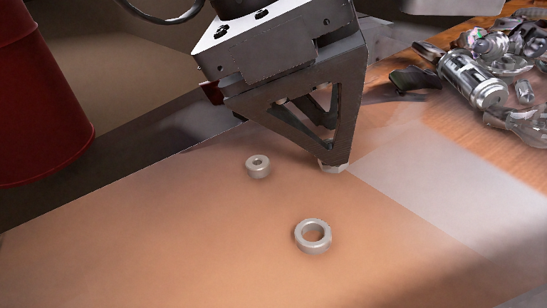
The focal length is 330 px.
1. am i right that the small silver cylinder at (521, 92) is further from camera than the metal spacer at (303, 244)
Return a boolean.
True
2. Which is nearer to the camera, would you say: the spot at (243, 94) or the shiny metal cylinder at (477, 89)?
spot at (243, 94)
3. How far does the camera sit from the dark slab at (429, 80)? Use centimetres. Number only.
27.9
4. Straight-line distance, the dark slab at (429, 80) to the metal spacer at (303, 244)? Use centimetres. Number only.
19.4
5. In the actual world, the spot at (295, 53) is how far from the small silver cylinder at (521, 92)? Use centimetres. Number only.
22.6
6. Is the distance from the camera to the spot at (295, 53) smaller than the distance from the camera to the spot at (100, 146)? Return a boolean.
True
